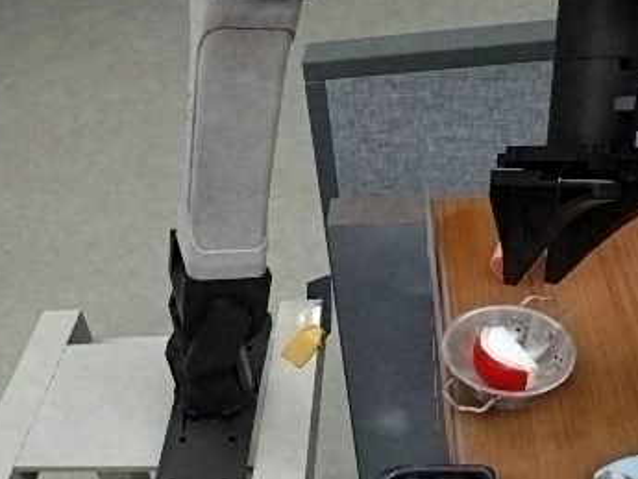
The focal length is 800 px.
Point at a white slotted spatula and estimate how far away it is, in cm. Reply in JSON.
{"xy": [631, 465], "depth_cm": 54.4}
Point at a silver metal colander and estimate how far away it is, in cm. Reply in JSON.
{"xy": [459, 341], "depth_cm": 63.9}
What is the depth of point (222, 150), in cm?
49.9
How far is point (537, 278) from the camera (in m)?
0.717
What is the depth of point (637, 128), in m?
0.461
